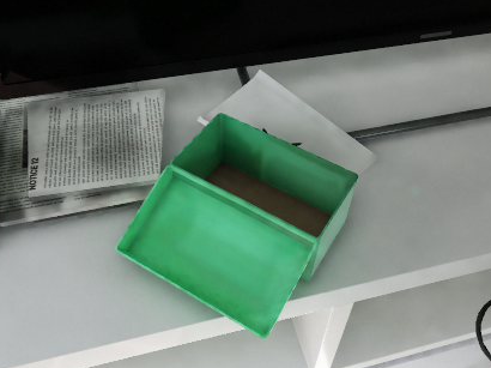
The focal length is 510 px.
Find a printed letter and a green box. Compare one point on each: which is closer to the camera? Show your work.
Printed letter: pixel (111, 142), depth ~ 49.3 cm
Green box: pixel (234, 225), depth ~ 40.9 cm
Comparison: 40.9 < 49.3
Answer: green box
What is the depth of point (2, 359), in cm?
37.7
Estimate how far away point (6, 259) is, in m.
0.43
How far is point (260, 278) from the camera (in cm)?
39.1
